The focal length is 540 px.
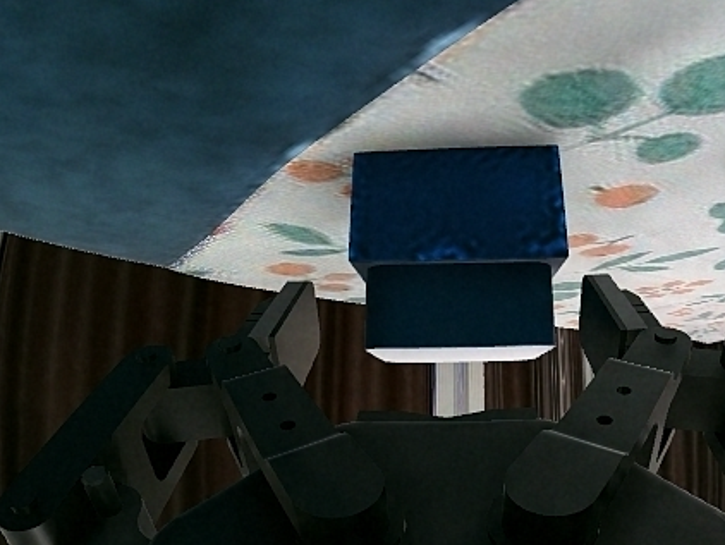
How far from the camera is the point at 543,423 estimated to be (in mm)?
84

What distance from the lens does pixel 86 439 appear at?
85mm

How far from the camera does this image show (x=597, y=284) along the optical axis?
132 millimetres

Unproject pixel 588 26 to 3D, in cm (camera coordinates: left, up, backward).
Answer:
(-4.6, 5.1, -9.8)

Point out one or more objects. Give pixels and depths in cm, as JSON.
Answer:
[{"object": "blue box", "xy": [459, 274], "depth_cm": 15.3}]

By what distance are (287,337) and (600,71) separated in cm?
9.9

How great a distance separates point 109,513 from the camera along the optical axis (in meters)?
0.077

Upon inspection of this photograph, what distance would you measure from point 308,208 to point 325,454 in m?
0.153

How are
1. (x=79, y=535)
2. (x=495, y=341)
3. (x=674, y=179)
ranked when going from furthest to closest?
(x=674, y=179) > (x=495, y=341) > (x=79, y=535)

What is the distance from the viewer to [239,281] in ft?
1.104

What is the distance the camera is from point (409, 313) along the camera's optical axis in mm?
152

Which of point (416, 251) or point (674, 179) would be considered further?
point (674, 179)

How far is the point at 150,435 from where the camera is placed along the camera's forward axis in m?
0.114

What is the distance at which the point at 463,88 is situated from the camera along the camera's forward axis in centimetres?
12.6

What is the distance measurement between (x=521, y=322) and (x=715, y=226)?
0.150 metres

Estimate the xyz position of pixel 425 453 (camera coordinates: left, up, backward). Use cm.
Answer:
(-0.9, -2.8, -8.1)

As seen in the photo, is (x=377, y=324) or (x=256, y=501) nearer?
(x=256, y=501)
